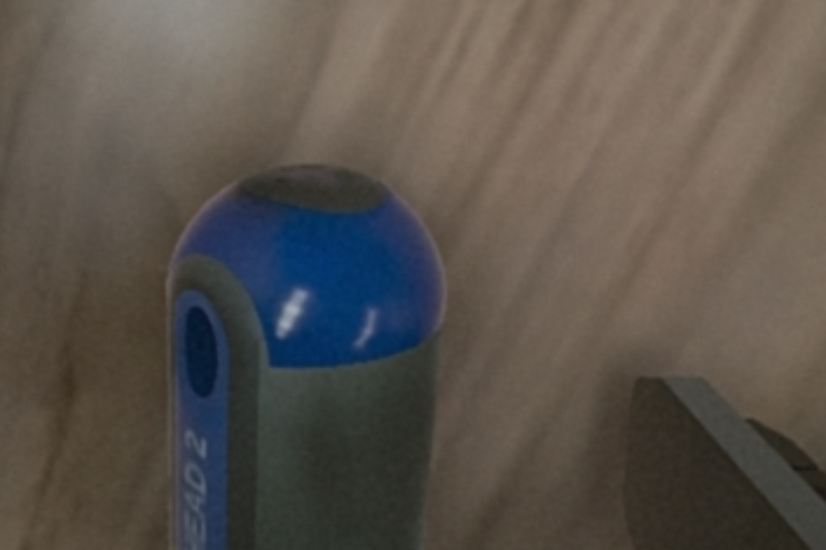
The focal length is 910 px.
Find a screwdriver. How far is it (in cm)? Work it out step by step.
Pixel: (331, 492)
Opposite edges: (169, 449), (432, 449)
Apparent size = 432 - 169 = 263 px
Actual size ≈ 3.1 cm
Distance = focal length * actual size / apparent size = 910 * 3.1 / 263 = 10.7 cm
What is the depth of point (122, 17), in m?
0.123
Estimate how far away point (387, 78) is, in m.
0.123
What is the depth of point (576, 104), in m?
0.123
